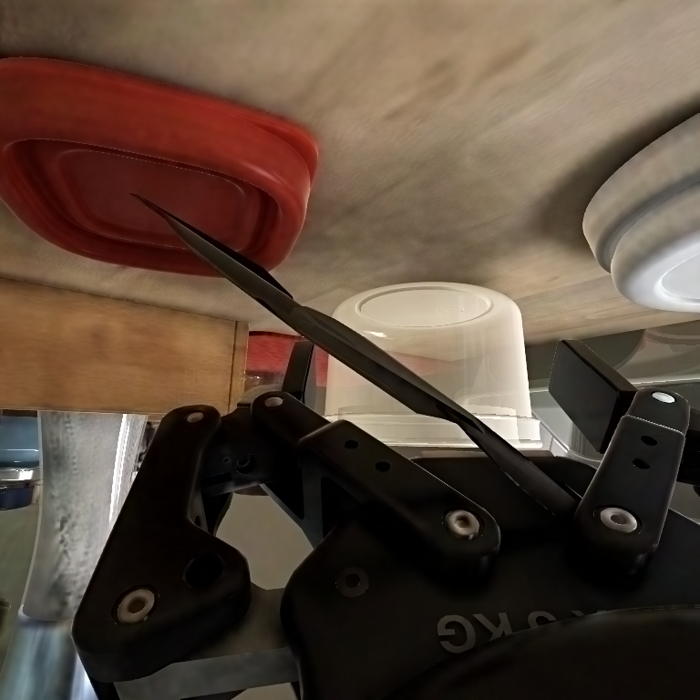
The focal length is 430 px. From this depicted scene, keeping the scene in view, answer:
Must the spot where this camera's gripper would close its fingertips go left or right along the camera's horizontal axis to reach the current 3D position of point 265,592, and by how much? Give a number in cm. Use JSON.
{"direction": "left", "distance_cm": 4.4}

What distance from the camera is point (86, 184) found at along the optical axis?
0.099 m

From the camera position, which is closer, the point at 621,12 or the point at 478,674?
the point at 478,674

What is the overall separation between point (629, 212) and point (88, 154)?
0.383 ft

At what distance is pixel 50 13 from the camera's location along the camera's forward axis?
0.213ft

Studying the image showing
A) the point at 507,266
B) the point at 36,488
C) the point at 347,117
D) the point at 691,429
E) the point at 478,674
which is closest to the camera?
the point at 478,674

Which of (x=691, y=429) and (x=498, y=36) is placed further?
(x=691, y=429)

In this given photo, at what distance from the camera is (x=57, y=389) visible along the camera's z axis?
177mm

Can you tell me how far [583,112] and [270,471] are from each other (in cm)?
10.5

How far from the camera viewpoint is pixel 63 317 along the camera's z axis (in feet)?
0.598

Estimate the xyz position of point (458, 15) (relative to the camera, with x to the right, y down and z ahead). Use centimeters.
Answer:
(1.6, -4.9, 6.4)

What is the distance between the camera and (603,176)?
0.332ft

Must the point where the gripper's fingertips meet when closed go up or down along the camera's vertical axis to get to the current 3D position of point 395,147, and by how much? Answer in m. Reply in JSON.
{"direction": "up", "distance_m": 0.044}

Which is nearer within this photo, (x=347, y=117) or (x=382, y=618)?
(x=382, y=618)

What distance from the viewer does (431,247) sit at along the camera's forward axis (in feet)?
0.460

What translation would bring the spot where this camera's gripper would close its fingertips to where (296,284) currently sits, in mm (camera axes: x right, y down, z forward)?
(-52, -27, 8)

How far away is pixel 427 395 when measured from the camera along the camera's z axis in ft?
0.252

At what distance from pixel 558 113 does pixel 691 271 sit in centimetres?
5.6

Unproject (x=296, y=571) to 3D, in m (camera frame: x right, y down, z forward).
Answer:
(-0.009, 0.036, 0.070)

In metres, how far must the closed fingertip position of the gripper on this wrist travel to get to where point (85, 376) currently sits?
0.144

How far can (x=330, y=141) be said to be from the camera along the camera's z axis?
91 mm

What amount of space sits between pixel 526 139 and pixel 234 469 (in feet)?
0.328

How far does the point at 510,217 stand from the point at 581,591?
9.2 centimetres

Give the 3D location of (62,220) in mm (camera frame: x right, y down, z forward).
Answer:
(-75, -34, 113)

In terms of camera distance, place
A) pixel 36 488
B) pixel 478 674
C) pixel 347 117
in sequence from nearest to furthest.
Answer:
pixel 478 674 < pixel 347 117 < pixel 36 488

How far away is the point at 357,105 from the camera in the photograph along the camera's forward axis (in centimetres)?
8.1

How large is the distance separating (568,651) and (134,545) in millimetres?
64
